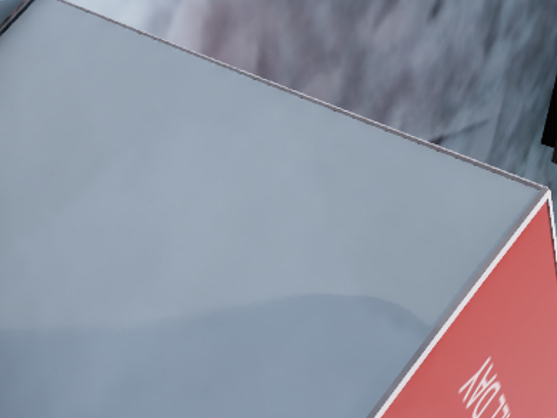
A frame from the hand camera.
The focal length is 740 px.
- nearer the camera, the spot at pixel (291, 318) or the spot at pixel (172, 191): The spot at pixel (291, 318)
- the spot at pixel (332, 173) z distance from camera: 5.5 inches
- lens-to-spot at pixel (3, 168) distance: 7.1 inches
